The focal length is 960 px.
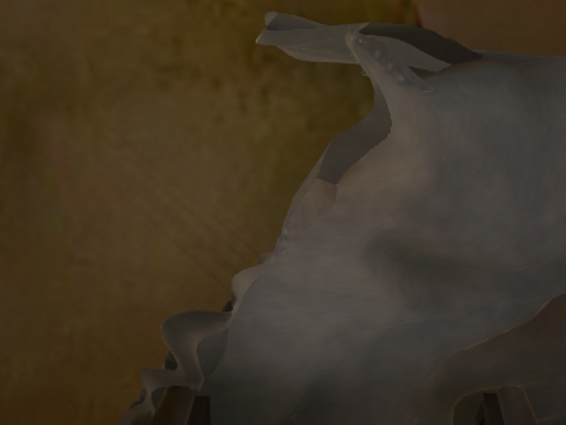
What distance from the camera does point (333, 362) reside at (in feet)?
0.47

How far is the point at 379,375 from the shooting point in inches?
5.65

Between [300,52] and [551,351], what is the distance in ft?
0.25

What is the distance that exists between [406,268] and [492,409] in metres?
0.02

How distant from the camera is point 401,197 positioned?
0.449ft

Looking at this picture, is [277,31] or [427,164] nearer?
[427,164]

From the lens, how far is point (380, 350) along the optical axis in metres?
0.14

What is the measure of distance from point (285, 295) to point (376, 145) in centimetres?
2.5

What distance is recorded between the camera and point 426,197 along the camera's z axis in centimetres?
13.7

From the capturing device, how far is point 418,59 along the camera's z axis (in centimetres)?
15.3

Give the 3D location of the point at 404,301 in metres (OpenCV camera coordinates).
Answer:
(0.017, 0.013, 0.138)

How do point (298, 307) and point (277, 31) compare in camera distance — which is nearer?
point (298, 307)

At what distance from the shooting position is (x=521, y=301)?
14.0cm

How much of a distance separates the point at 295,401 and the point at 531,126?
0.173ft

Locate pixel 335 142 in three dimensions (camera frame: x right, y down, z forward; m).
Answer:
(0.008, -0.010, 0.143)

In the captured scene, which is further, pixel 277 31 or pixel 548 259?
pixel 277 31

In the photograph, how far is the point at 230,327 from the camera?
0.14 meters

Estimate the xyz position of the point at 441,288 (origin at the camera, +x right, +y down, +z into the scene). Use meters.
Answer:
(0.023, 0.011, 0.141)

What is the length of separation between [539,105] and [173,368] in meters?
0.08

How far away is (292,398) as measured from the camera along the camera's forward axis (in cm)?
14.3
